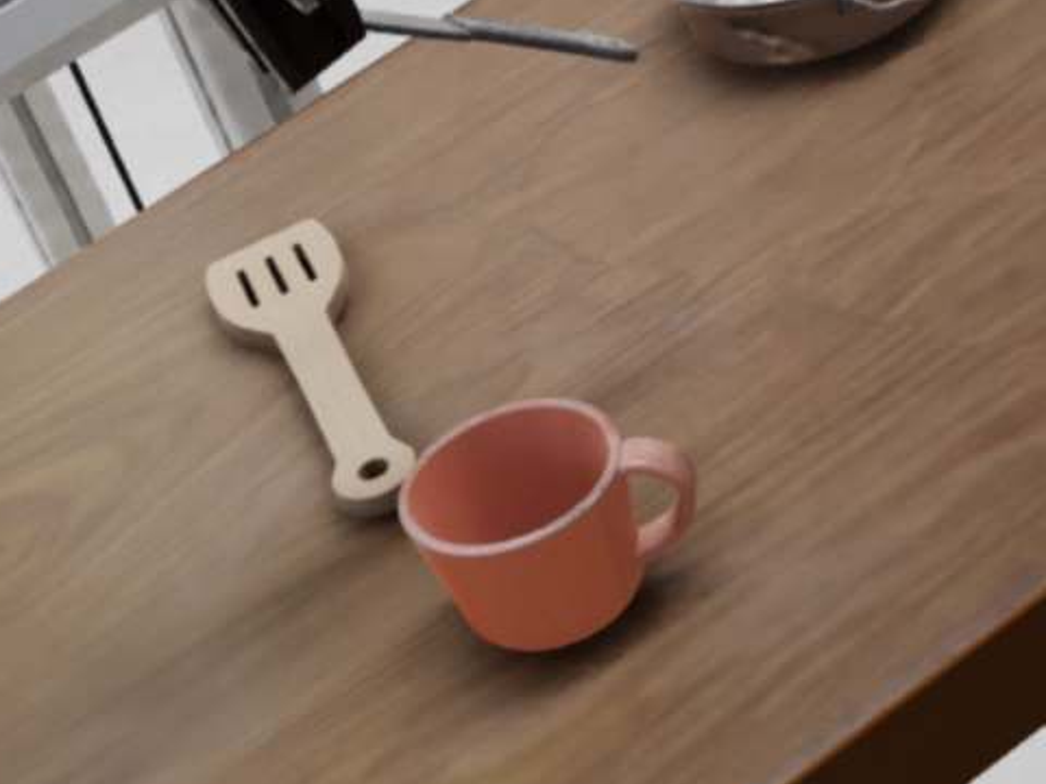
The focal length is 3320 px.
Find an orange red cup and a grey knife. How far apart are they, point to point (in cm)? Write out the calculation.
Orange red cup: pixel (530, 499), depth ≈ 87.6 cm
Grey knife: pixel (432, 29), depth ≈ 85.0 cm
Difference in the image plane ≈ 12.4 cm
Depth difference = 87.6 - 85.0 = 2.6 cm
Distance = √(difference in the image plane² + depth difference²) = √(12.4² + 2.6²) = 12.7 cm
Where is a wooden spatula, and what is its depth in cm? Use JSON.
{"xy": [332, 390], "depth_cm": 96.1}
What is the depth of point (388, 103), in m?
1.101
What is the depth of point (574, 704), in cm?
83.0
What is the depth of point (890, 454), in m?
0.864
